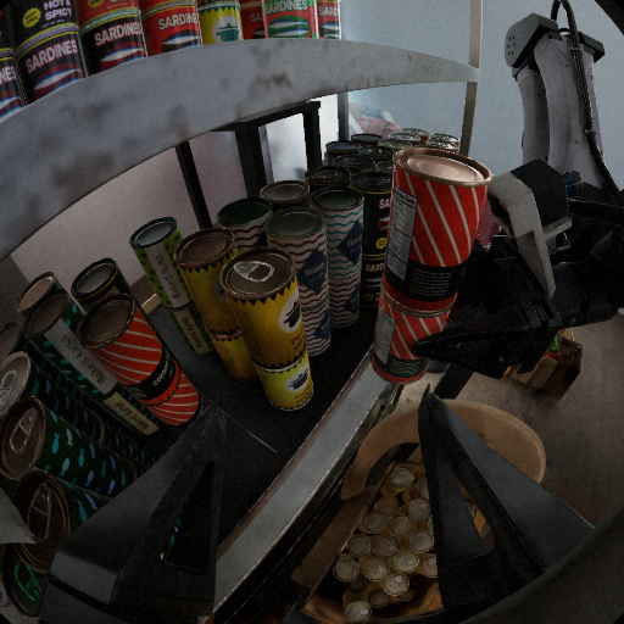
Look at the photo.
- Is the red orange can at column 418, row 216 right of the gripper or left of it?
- Right.
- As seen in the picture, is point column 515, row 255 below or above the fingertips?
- Above.
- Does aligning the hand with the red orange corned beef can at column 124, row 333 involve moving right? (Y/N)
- N.
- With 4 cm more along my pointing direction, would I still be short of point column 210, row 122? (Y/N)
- N.
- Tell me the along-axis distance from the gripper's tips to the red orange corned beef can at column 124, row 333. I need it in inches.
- 2.8 in.
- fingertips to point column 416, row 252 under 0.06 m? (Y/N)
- N.
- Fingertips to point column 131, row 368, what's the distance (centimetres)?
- 16.3 cm.
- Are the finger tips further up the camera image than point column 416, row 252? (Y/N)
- N.
